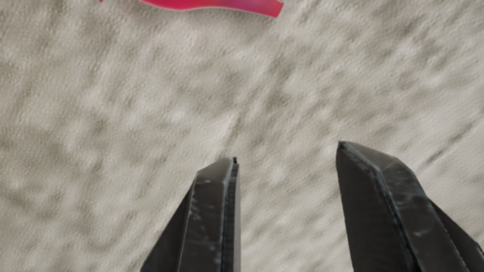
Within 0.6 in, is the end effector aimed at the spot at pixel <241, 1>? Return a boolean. false
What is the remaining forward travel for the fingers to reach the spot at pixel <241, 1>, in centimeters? approx. 4.1 cm
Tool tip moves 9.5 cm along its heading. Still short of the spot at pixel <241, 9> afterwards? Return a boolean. false
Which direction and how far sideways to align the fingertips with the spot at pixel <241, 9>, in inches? left: 0.5 in
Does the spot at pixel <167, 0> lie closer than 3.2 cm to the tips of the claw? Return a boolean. false
